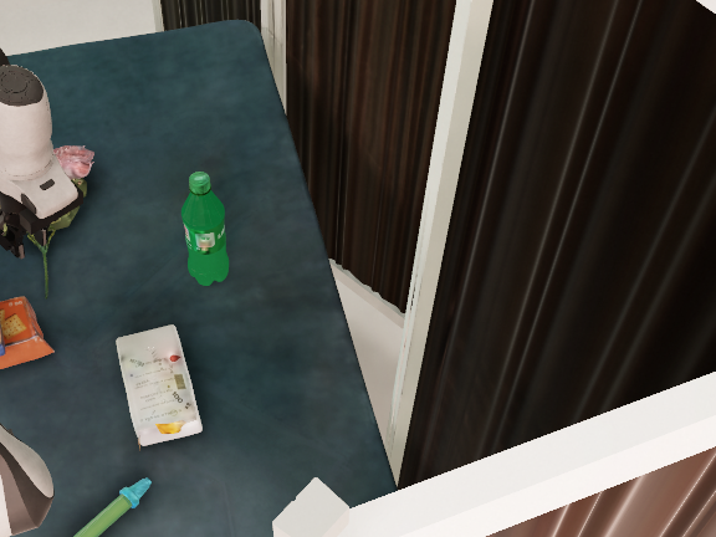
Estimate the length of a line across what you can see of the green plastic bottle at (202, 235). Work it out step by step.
Physical span ≈ 6.0 cm
Edge pixels: (185, 237), (224, 233)
Apparent span = √((224 − 185)² + (237 − 233)²) = 39 px
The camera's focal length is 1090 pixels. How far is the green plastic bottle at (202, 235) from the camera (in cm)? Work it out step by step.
Depth = focal length × physical span / apparent span = 1090 × 6.0 / 39 = 167.7 cm
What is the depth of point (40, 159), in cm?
145.2
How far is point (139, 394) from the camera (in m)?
1.55
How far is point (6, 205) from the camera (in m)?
1.52
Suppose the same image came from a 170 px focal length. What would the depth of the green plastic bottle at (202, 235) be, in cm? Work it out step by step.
Depth = focal length × physical span / apparent span = 170 × 6.0 / 39 = 26.2 cm
